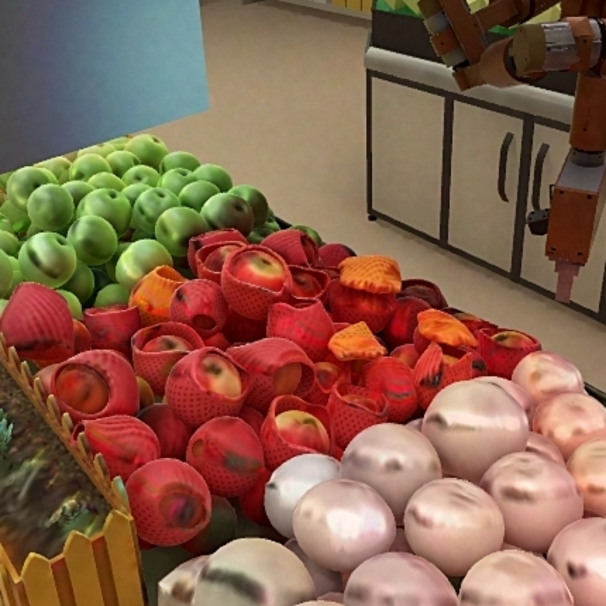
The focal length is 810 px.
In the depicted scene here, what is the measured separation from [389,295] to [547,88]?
172.7 centimetres

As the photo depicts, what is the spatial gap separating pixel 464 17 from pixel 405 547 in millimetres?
697

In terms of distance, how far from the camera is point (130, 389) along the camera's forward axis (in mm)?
851

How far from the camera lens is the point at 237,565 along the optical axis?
0.674 m

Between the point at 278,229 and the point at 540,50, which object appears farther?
the point at 278,229

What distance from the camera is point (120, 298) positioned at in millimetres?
1156

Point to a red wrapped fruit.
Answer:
[45, 320]

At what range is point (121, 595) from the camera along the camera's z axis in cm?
71.2

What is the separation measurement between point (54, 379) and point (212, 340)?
0.281m

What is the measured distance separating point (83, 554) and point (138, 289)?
46.8 centimetres

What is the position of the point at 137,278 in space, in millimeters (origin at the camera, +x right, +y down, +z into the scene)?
(-231, -35, 1118)

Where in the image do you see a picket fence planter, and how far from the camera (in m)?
[27, 522], 0.709 m

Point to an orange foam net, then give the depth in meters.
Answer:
(375,278), 1.050 meters

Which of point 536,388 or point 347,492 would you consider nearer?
point 347,492

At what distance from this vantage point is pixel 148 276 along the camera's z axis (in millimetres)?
1078

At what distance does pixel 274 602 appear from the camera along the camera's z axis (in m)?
0.661

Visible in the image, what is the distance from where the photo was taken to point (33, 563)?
0.635m

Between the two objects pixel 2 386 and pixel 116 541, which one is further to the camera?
pixel 2 386

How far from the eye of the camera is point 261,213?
1.336 metres

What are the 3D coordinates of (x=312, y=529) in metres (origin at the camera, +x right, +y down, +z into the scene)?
(0.007, 0.193, 0.718)
